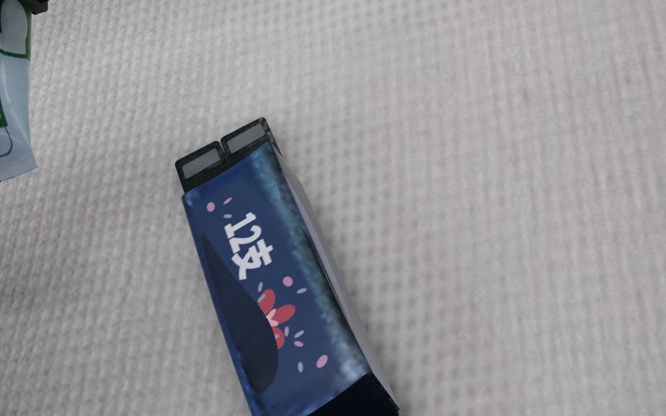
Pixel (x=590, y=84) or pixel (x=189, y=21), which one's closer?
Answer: Pixel (x=590, y=84).
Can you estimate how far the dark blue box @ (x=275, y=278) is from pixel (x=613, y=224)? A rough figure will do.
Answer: 17 centimeters.
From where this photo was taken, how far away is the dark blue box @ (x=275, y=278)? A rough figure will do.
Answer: 52 centimeters.
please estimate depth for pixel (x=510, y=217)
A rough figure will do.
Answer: 56 centimeters.
